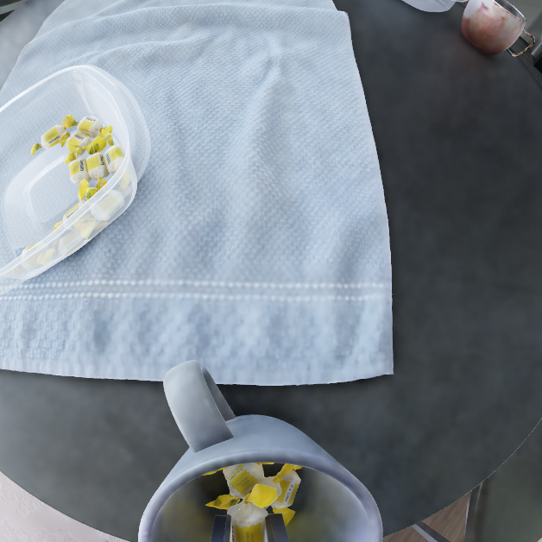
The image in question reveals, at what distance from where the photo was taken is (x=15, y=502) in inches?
25.72

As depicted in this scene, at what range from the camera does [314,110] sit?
0.251 metres

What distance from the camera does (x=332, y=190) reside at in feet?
0.747

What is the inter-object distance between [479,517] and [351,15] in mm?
930

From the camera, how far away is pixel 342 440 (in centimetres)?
18.5

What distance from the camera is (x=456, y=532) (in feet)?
2.606

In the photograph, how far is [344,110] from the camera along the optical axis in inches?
10.05

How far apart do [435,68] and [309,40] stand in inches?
6.40

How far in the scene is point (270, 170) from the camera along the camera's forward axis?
8.85 inches

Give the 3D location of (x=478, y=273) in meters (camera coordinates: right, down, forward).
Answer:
(0.179, -0.004, 0.230)

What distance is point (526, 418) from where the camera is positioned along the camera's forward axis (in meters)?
0.201

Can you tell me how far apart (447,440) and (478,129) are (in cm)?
32.1

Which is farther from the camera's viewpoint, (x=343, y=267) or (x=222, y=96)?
(x=222, y=96)

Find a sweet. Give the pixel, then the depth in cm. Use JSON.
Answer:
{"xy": [251, 529], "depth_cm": 8.9}

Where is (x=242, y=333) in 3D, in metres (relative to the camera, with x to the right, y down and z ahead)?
(-0.018, 0.039, 0.194)

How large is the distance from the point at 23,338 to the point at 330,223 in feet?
0.787

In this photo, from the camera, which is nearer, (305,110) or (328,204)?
(328,204)

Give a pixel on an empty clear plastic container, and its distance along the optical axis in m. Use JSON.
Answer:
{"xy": [410, 1], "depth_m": 0.345}

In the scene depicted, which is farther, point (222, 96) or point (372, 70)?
point (372, 70)
